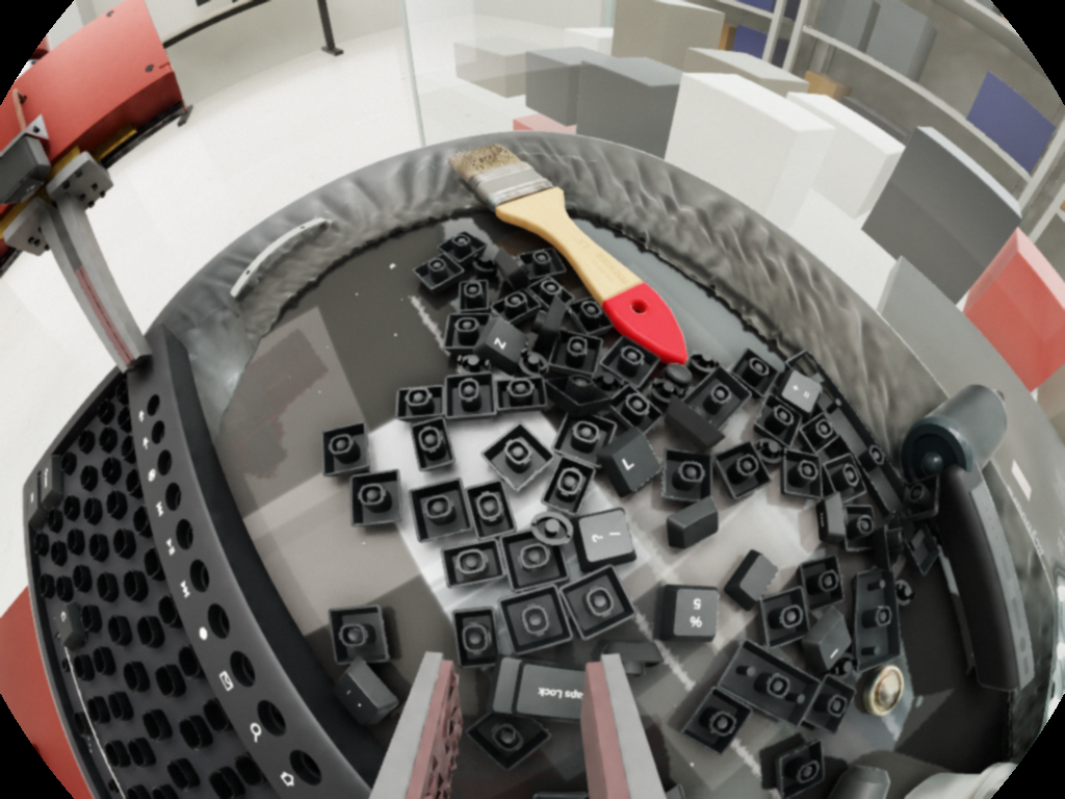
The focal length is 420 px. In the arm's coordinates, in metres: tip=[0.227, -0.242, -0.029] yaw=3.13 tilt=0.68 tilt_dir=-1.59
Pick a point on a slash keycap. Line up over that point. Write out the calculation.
Slash keycap: pixel (612, 545)
Going straight down, the gripper lands at: (524, 676)
Error right in the image ~ 0.025 m
Error up in the image ~ 0.037 m
Image right, in the arm's axes = (cos(yaw), sin(yaw)) = (cos(3.13), sin(3.13)) = (-1.000, 0.012)
Image up, in the arm's axes = (-sin(yaw), cos(yaw)) = (-0.012, -1.000)
Move = error right * image right + error up * image up = 0.025 * (-1.000, 0.012) + 0.037 * (-0.012, -1.000) = (-0.025, -0.037) m
New position = tip + move = (0.227, -0.242) + (-0.025, -0.037) = (0.202, -0.279) m
Length of the move = sqrt((-0.025)**2 + (-0.037)**2) = 0.045 m
Lined up before moving (within 0.02 m)? 0.045 >= 0.02, so no
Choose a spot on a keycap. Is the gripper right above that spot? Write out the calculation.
Keycap: pixel (579, 398)
Going straight down, the gripper lands at: (524, 676)
Error right in the image ~ 0.017 m
Error up in the image ~ 0.085 m
Image right, in the arm's axes = (cos(yaw), sin(yaw)) = (cos(3.13), sin(3.13)) = (-1.000, 0.012)
Image up, in the arm's axes = (-sin(yaw), cos(yaw)) = (-0.012, -1.000)
Move = error right * image right + error up * image up = 0.017 * (-1.000, 0.012) + 0.085 * (-0.012, -1.000) = (-0.018, -0.085) m
New position = tip + move = (0.227, -0.242) + (-0.018, -0.085) = (0.209, -0.327) m
Length of the move = sqrt((-0.018)**2 + (-0.085)**2) = 0.087 m
Lined up (within 0.02 m)? 0.087 >= 0.02, so no
